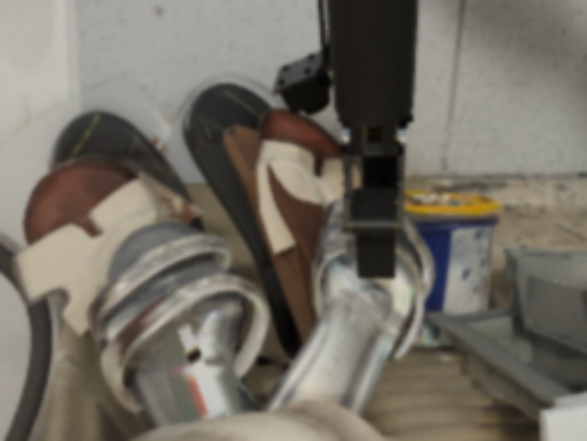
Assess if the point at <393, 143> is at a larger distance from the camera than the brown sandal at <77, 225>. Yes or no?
No
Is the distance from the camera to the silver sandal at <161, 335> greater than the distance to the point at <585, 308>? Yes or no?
Yes
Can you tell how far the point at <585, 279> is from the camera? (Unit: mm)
460 mm
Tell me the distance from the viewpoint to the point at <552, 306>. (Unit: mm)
423 mm
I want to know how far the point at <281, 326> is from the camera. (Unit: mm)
586 mm
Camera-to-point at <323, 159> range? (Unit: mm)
573 mm
